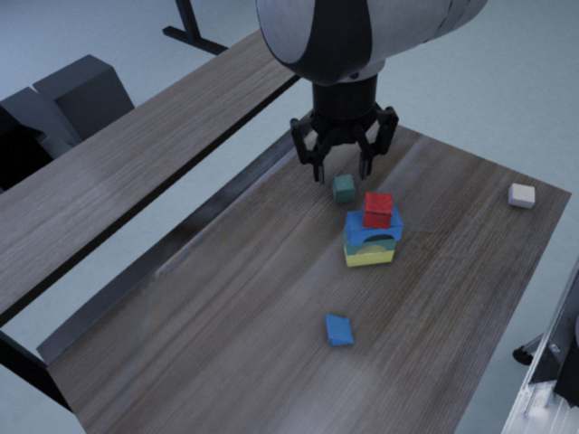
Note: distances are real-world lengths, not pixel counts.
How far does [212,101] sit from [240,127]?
2.59 inches

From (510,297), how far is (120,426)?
0.48 meters

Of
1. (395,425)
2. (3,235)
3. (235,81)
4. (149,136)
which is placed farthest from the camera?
(235,81)

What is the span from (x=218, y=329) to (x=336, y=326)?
0.15m

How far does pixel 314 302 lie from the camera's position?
447mm

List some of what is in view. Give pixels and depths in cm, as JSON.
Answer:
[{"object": "green cube", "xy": [346, 189], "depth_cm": 51.5}, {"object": "green arch block", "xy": [378, 240], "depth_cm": 42.3}, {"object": "cream block", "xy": [526, 201], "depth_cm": 49.0}, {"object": "blue rectangular block", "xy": [355, 221], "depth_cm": 40.6}, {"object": "blue triangular block", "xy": [339, 329], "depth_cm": 40.7}, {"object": "red cube", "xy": [384, 206], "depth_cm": 37.7}]

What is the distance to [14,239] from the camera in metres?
0.39

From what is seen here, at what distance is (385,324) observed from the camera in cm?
42.2

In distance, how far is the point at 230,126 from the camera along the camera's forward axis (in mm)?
467

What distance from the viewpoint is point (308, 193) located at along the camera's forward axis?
21.88 inches

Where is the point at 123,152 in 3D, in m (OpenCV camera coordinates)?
(-0.218, -0.085, 0.456)

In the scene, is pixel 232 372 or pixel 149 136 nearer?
pixel 232 372

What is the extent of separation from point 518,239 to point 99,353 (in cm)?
56.8

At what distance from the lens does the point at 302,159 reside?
1.539ft

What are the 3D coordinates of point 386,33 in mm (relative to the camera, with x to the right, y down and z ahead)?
(63, -118, 224)

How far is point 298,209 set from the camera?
0.54 metres

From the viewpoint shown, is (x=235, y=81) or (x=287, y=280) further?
(x=235, y=81)

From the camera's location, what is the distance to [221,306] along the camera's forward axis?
0.46 m
